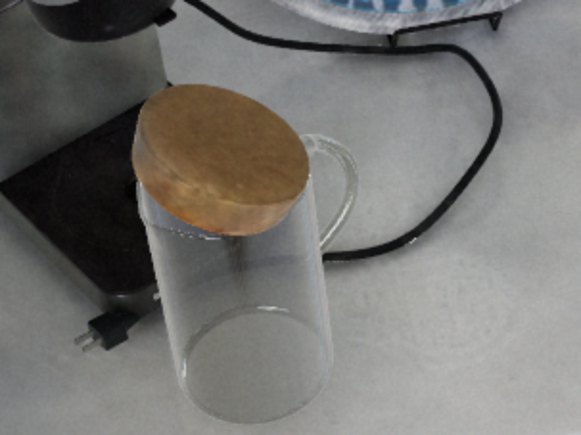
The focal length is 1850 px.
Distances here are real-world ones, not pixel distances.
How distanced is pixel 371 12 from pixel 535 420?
444 millimetres

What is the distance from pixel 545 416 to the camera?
1278 mm

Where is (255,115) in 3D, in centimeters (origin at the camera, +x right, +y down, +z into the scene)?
(-2.2, -6.6, 120.5)

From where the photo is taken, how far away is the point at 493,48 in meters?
1.558

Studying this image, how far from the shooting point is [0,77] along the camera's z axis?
138.1cm

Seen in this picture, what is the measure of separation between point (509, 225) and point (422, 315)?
11.1 centimetres

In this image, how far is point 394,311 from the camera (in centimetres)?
136.0

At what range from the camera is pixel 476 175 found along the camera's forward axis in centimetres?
145.2

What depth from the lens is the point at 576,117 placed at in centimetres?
148.8

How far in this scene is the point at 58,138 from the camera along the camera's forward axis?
1.455m

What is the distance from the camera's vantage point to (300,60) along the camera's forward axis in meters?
1.572

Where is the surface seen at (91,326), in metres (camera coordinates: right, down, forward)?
(-0.145, 0.079, 1.349)
